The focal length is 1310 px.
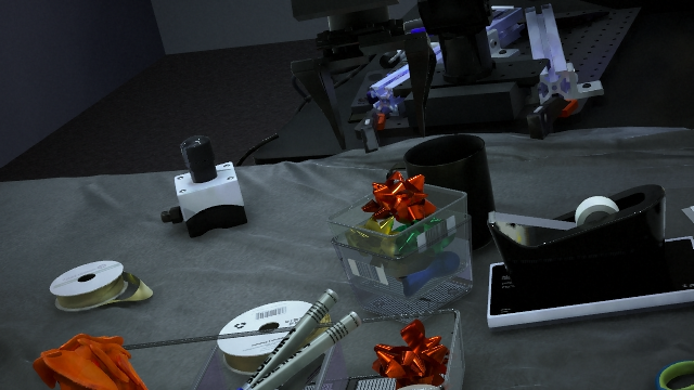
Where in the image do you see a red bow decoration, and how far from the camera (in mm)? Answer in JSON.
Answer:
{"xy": [406, 364], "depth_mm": 1079}

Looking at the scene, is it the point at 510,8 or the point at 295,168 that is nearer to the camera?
the point at 295,168

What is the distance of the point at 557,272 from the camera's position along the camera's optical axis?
3.876 ft

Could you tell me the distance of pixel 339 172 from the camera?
1621 mm

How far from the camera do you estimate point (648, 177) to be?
4.620ft

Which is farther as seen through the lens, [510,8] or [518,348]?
[510,8]

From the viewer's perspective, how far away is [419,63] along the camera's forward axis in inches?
46.31

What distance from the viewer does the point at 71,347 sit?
1.09m

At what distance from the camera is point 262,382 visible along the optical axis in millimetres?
1076

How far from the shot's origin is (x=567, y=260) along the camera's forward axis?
1175 mm

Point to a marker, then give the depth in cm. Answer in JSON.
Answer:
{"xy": [313, 316], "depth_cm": 112.0}

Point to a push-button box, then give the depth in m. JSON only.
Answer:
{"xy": [206, 206], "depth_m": 1.516}

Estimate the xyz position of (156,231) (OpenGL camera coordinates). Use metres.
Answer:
(-0.229, -0.044, -1.570)

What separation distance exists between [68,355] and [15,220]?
2.249ft

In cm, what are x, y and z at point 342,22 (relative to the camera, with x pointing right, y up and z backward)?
(-0.4, 15.7, -118.7)

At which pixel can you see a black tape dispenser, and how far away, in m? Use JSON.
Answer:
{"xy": [634, 229], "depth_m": 1.152}

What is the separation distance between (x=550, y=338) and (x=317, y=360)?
0.20 metres

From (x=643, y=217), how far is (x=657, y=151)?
322mm

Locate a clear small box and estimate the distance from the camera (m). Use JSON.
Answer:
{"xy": [452, 215], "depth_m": 1.196}

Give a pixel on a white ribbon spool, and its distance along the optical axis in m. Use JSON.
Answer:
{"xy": [75, 285], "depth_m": 1.421}

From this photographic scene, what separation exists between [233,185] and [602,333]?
54.4 cm

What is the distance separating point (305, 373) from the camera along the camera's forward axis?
1.10 m
